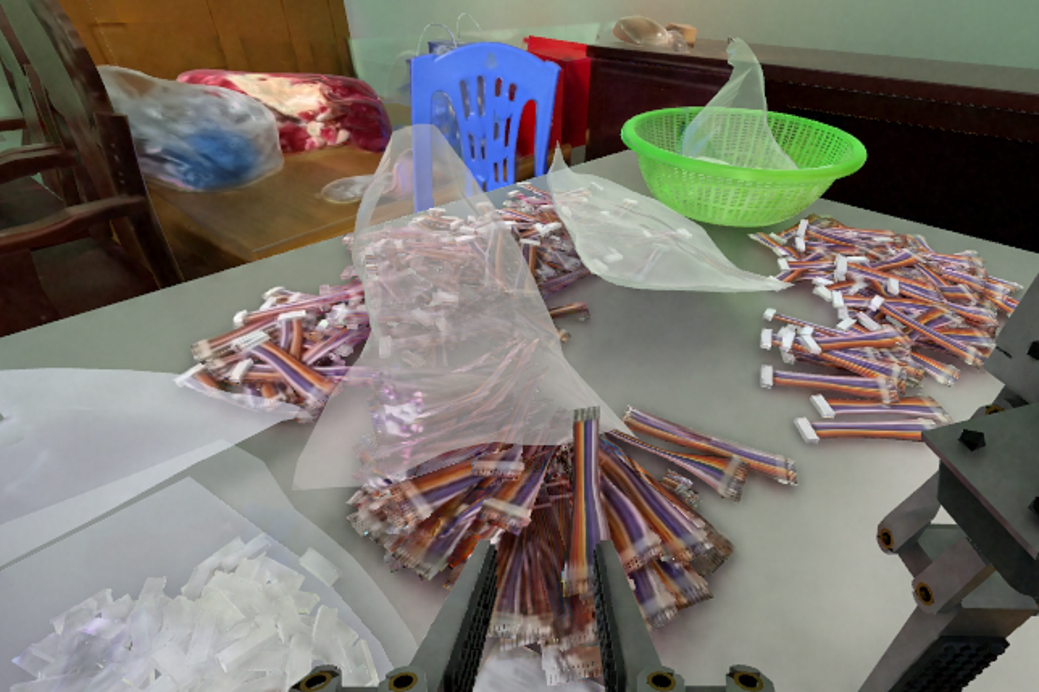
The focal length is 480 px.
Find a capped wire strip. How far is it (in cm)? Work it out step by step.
Position in the image: (931, 408)
Edge pixels: (813, 404), (941, 407)
Size in pixels = sqrt((941 - 813)**2 + (407 - 404)**2) = 128 px
Physical size ~ 10.2 cm
Distance from the camera = focal length * physical size / size in pixels = 480 * 10.2 / 128 = 38.2 cm
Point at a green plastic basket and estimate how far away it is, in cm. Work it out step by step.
Position in the image: (712, 202)
Edge pixels: (637, 161), (843, 175)
Size in pixels = sqrt((843 - 637)**2 + (175 - 161)**2) = 206 px
Physical size ~ 24.9 cm
Distance from the camera = focal length * physical size / size in pixels = 480 * 24.9 / 206 = 58.0 cm
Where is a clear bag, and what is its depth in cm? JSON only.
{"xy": [433, 239], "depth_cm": 32.6}
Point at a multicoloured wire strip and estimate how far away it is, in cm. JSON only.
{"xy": [586, 494], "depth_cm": 25.0}
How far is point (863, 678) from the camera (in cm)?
22.5
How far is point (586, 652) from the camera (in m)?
0.219
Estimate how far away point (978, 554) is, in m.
0.123
